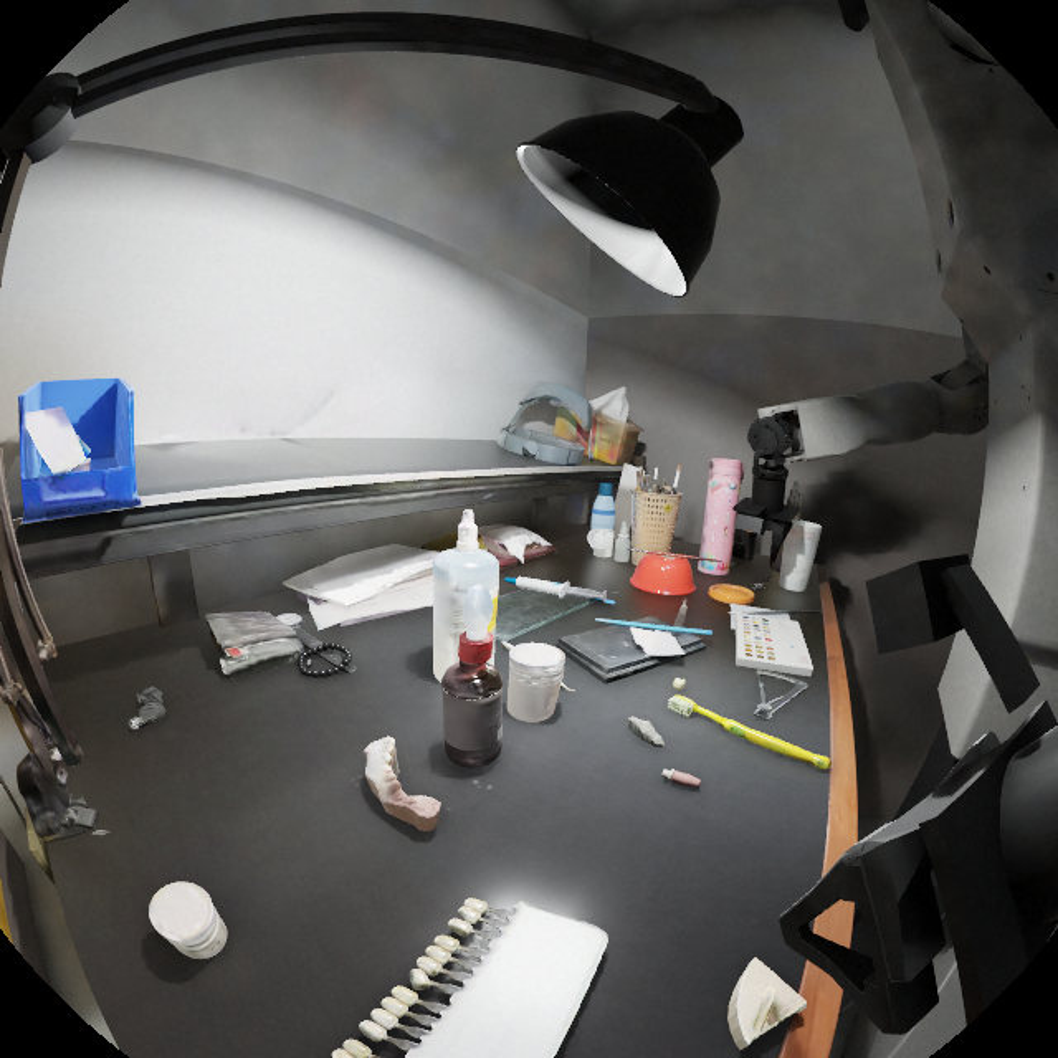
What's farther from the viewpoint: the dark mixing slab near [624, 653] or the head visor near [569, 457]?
The head visor
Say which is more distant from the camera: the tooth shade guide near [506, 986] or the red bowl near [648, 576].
The red bowl
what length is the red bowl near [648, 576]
Approximately 3.8 inches
